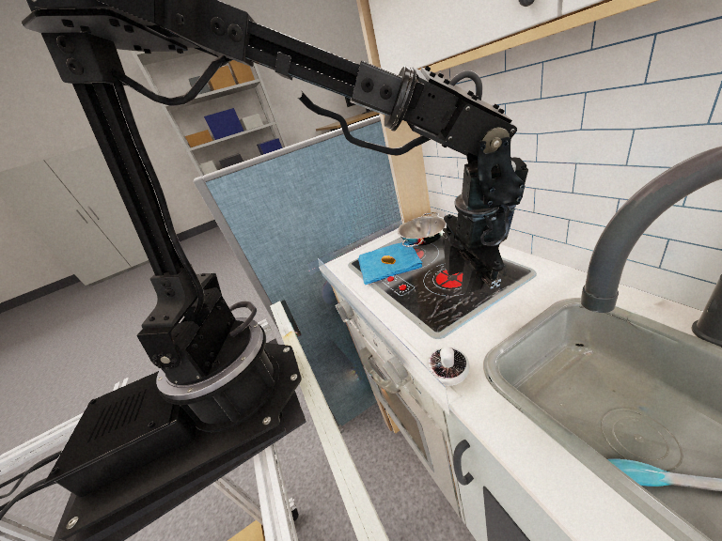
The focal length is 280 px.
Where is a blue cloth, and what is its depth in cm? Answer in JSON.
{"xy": [381, 270], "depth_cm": 51.3}
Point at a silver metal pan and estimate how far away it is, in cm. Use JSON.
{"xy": [410, 230], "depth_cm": 60.5}
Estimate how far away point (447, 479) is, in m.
0.48
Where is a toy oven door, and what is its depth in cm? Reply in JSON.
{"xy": [415, 426], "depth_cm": 51.9}
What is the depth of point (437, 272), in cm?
47.2
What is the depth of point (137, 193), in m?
0.22
